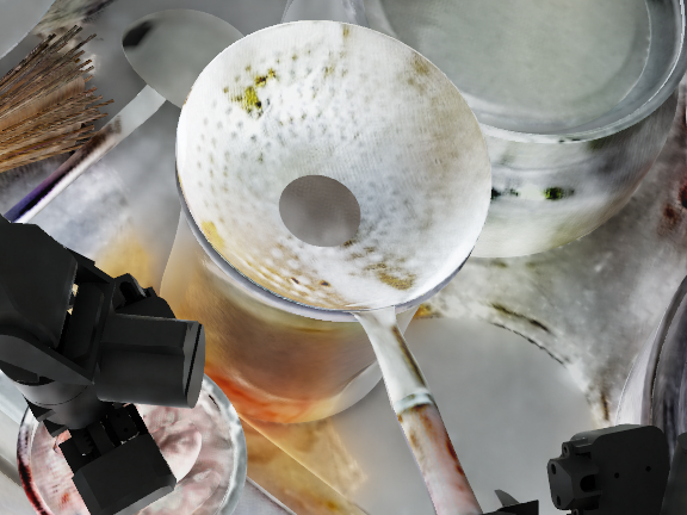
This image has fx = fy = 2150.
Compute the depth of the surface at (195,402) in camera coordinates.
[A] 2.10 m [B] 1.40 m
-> [B]
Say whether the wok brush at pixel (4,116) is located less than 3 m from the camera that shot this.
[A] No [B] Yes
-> [B]
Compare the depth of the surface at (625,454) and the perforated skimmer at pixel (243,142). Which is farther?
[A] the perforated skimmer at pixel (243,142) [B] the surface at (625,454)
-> [A]
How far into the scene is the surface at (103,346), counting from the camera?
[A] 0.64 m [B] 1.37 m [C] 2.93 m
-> [B]
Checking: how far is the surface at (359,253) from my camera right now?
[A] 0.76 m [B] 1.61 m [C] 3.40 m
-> [B]
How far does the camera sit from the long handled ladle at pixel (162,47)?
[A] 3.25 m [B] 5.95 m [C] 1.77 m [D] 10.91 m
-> [C]
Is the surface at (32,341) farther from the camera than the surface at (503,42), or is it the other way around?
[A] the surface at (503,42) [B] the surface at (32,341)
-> [A]
